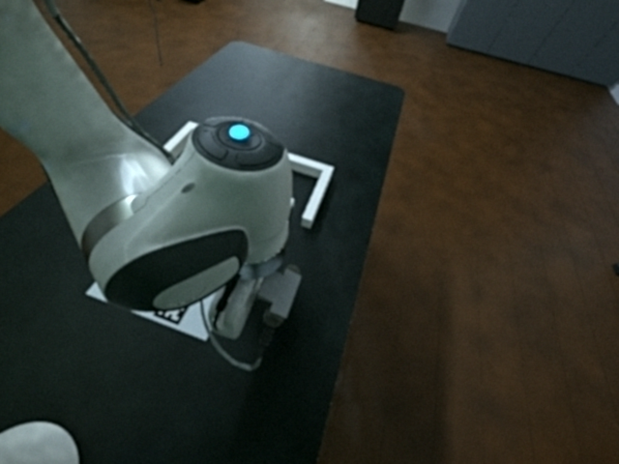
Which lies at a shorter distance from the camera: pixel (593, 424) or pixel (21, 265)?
pixel (21, 265)

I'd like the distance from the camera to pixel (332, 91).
87.8 centimetres

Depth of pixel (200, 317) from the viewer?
44.7 centimetres

